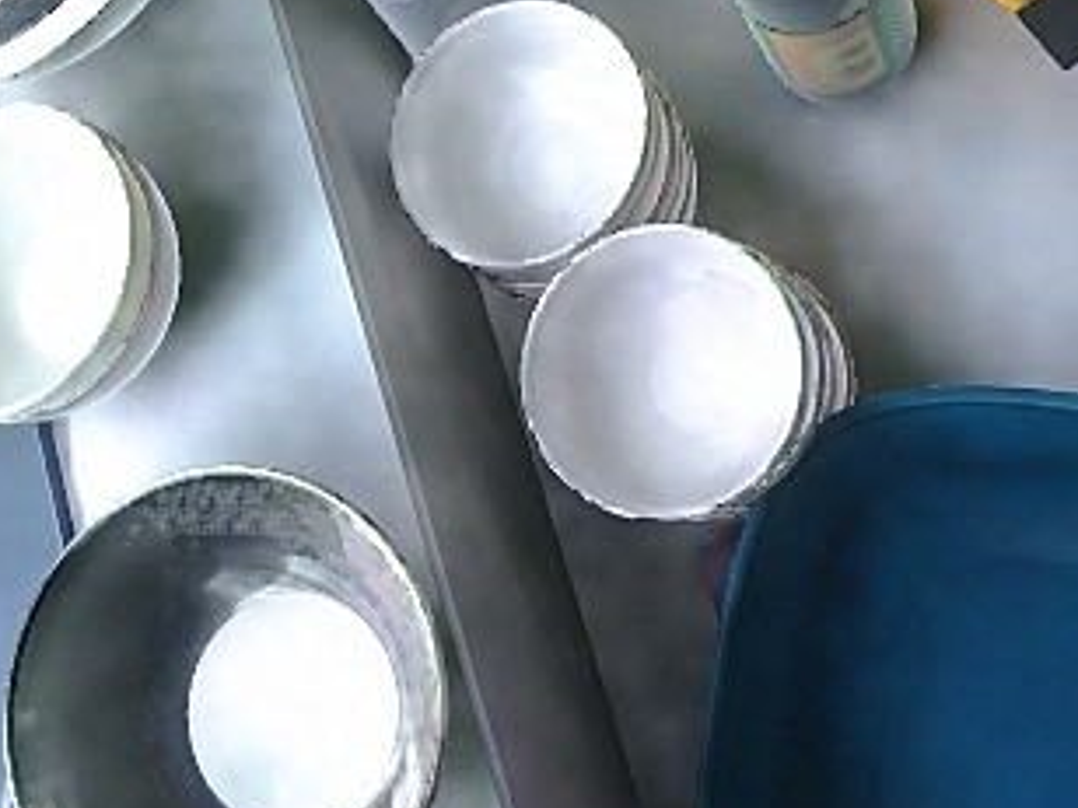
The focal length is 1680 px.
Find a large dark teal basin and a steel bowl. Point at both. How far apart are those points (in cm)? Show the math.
Large dark teal basin: at (1065, 704), depth ≈ 68.4 cm
Steel bowl: at (124, 795), depth ≈ 61.5 cm
Offset in the image plane ≈ 37.0 cm
Depth offset = 68.4 − 61.5 = 6.9 cm
Total distance = √(offset in the image plane² + depth offset²) = √(37.0² + 6.9²) = 37.6 cm
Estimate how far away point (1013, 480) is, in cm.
68.9
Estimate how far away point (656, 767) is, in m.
0.744
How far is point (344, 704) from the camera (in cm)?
61.2
